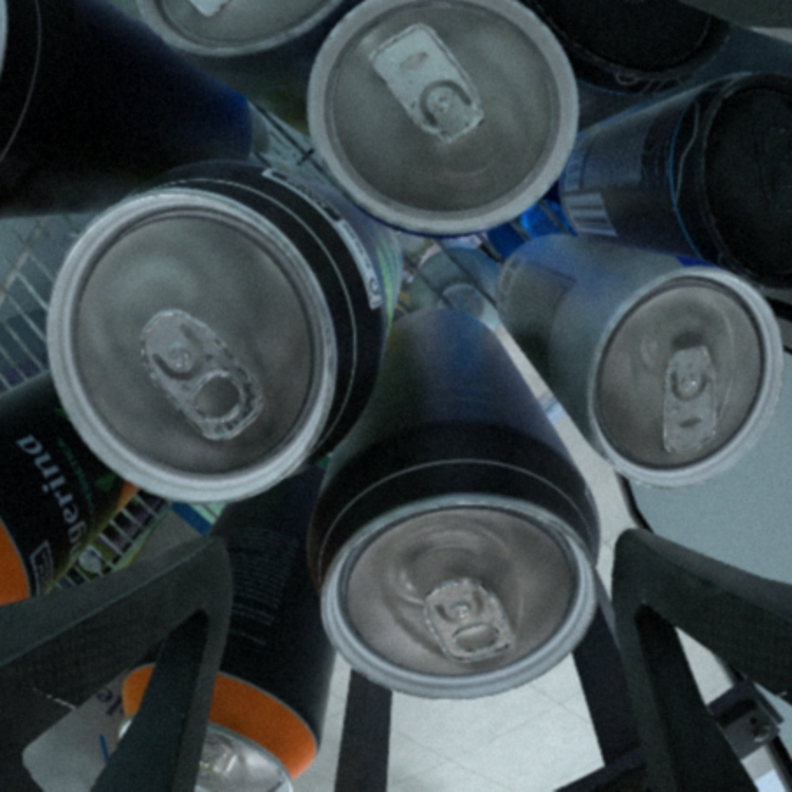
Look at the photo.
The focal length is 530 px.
lateral correction for point (722, 193) = Right.
fingertips → point (410, 97) = 3.4 inches.
point (465, 162) in-plane end effector correction = Right: 0.3 inches, up: 2.8 inches.
fingertip advance needed to reach point (465, 162) = 1.0 inches.
point (722, 193) forward distance from tips along the gripper's axis = 1.3 inches.
